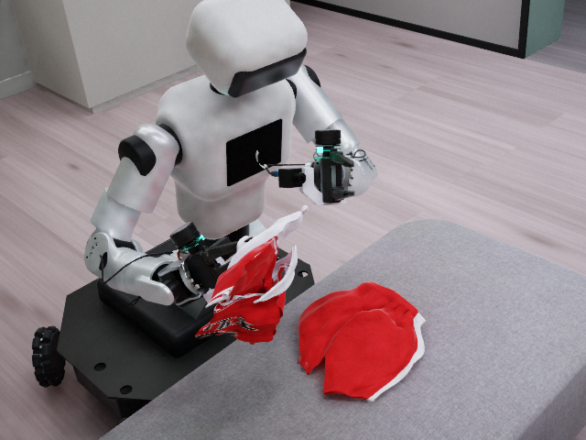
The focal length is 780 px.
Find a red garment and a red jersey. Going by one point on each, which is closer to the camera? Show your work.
Red garment: pixel (385, 332), depth ≈ 142.2 cm
Red jersey: pixel (239, 303), depth ≈ 117.1 cm
Comparison: 117.1 < 142.2
Closer: red jersey
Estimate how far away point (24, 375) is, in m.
2.039
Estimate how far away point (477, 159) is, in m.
2.777
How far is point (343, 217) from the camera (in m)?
2.537
